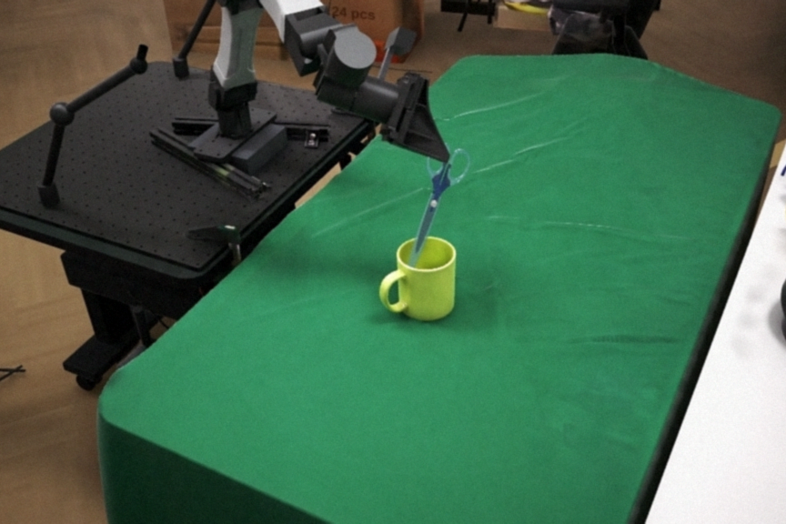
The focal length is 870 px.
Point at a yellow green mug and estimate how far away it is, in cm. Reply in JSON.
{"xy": [423, 287], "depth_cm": 125.6}
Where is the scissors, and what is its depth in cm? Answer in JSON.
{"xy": [436, 180], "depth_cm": 124.0}
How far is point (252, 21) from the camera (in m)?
1.446
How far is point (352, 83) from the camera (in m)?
1.154
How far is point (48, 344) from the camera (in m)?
2.438
